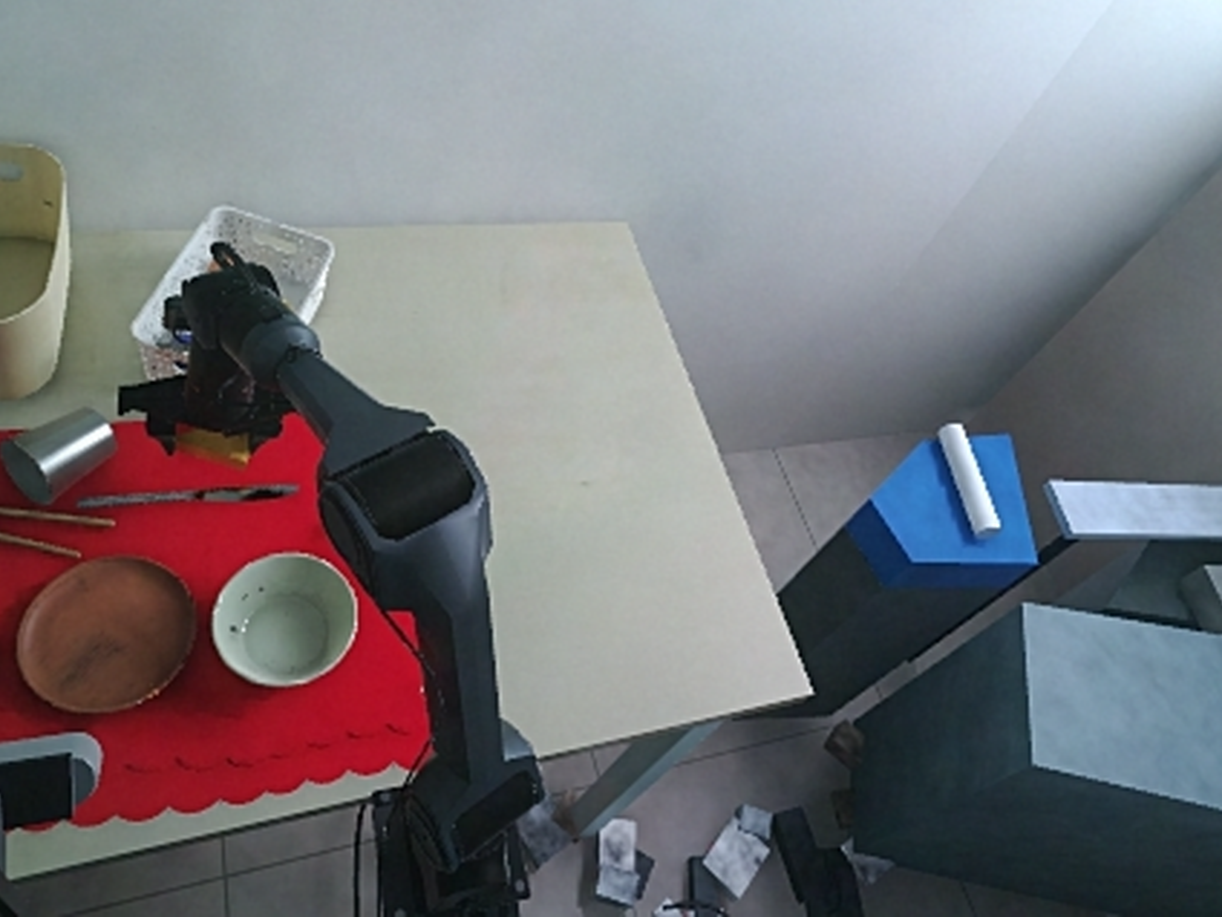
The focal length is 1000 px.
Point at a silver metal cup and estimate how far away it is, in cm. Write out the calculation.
Pixel: (93, 442)
Endpoints: (13, 481), (100, 413)
Size in pixels = sqrt((100 - 13)^2 + (481 - 413)^2) = 110 px
True size: about 10.6 cm
Depth = focal length * true size / size in pixels = 1000 * 10.6 / 110 = 96.4 cm
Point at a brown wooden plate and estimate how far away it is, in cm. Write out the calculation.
Pixel: (134, 618)
Endpoints: (105, 557), (105, 714)
Size in pixels = 714 - 557 = 157 px
True size: about 14.7 cm
Depth = focal length * true size / size in pixels = 1000 * 14.7 / 157 = 93.6 cm
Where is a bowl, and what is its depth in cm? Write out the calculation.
Pixel: (255, 609)
Endpoints: (211, 619), (356, 619)
Size in pixels = 356 - 211 = 145 px
True size: about 13.0 cm
Depth = focal length * true size / size in pixels = 1000 * 13.0 / 145 = 89.7 cm
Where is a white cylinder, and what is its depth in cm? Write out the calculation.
Pixel: (989, 523)
Endpoints: (948, 425), (989, 535)
Size in pixels = sqrt((989 - 948)^2 + (535 - 425)^2) = 117 px
True size: about 17.3 cm
Depth = focal length * true size / size in pixels = 1000 * 17.3 / 117 = 147.9 cm
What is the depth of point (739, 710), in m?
1.05
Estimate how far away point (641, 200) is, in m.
1.44
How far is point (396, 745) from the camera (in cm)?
94.0
